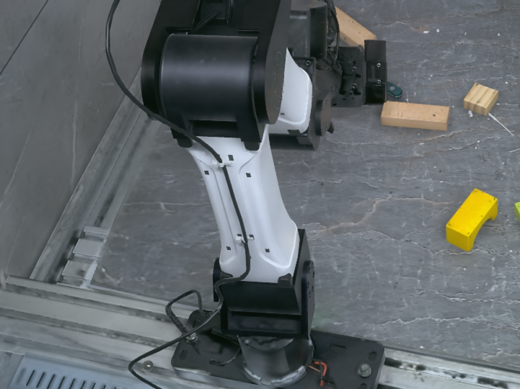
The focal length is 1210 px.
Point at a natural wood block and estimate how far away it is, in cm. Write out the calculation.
Pixel: (478, 94)
Edges: (467, 94), (494, 104)
Size in the image = √((494 − 467)² + (104 − 94)²) = 29 px
Actual size ≈ 3.3 cm
Depth = focal length × actual size / size in the image = 1210 × 3.3 / 29 = 137.7 cm
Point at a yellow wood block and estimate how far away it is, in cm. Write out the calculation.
Pixel: (456, 228)
Edges: (453, 244), (490, 195)
Size in the image = √((490 − 453)² + (244 − 195)²) = 61 px
Actual size ≈ 6.5 cm
Depth = focal length × actual size / size in the image = 1210 × 6.5 / 61 = 128.9 cm
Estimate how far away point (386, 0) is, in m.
1.50
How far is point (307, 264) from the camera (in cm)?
108.7
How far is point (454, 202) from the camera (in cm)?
129.7
